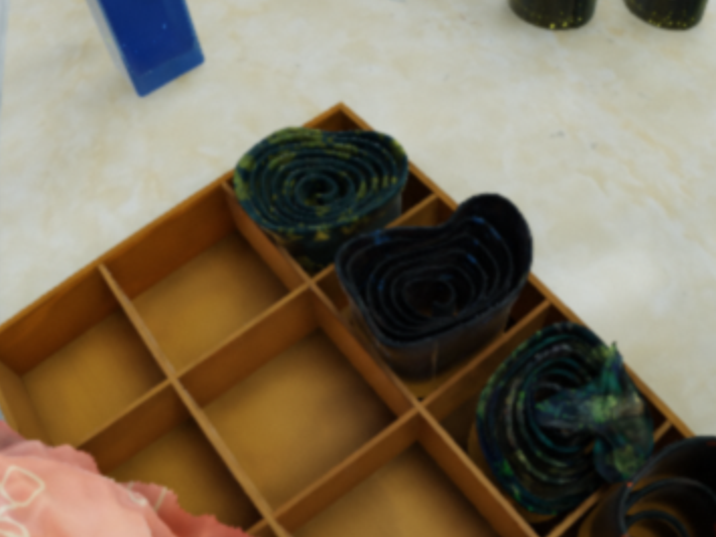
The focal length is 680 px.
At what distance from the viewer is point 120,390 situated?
0.364 m

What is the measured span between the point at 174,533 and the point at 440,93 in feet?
1.112

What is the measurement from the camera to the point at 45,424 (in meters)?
0.355

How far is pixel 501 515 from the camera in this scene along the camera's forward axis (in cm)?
28.7

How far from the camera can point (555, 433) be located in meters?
0.285

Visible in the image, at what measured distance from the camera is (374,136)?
36.8 centimetres

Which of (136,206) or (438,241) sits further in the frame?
(136,206)

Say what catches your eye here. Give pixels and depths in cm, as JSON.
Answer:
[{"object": "green rolled necktie", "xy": [523, 469], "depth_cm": 28.4}]

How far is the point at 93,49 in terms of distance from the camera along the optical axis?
1.739ft

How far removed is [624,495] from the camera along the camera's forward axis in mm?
249

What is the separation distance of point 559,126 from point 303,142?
185 mm

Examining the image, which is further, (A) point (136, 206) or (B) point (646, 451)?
(A) point (136, 206)

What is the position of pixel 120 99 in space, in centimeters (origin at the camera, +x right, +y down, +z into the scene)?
(-18.3, -13.0, 49.3)

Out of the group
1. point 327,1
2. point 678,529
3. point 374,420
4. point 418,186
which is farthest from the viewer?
point 327,1

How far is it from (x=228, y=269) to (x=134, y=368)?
0.266ft

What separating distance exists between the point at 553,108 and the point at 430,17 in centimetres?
13.1

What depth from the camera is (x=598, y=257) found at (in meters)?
0.392

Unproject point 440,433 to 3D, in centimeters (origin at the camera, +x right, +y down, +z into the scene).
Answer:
(3.7, 7.3, 29.5)
